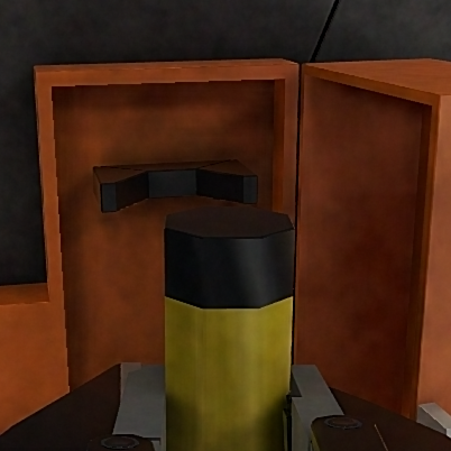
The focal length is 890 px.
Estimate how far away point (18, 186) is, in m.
0.194
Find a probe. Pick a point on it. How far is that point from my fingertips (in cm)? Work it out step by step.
Where the fingertips would meet: pixel (222, 447), depth ≈ 14.5 cm
Probe: pixel (248, 258), depth ≈ 11.7 cm
Ahead = object depth - fingertip depth = 11.7 - 14.5 = -2.8 cm
Right of the fingertips ≈ 0.2 cm
Down from the fingertips ≈ -3.0 cm
Total distance = √(ahead² + right² + down²) = √((-2.8)² + 0.2² + (-3.0)²) = 4.1 cm
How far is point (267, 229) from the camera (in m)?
0.120
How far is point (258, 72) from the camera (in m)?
0.182
